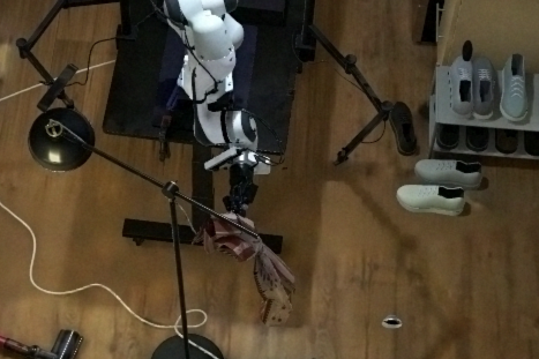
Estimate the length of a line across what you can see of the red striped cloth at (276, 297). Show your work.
Real span ≈ 25.0 cm
Edge pixels: (270, 249), (280, 326)
Span in pixels = sqrt((280 - 270)^2 + (326 - 249)^2) = 78 px
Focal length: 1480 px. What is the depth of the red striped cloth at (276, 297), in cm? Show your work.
Depth = focal length * real span / span in pixels = 1480 * 25.0 / 78 = 474.4 cm
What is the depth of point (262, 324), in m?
5.556
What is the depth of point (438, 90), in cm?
578.0
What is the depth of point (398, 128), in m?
5.947
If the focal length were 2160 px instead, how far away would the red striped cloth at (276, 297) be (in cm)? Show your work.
Depth = focal length * real span / span in pixels = 2160 * 25.0 / 78 = 692.3 cm
